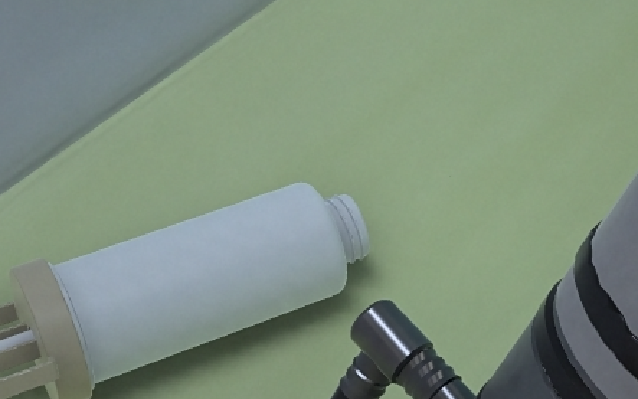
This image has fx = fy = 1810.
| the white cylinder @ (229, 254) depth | 0.62 m |
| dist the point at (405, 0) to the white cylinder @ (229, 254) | 0.19 m |
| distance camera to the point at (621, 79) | 0.73 m |
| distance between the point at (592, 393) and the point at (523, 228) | 0.39 m |
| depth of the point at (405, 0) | 0.77 m |
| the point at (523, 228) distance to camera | 0.67 m |
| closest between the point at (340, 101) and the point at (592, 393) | the point at (592, 393) |
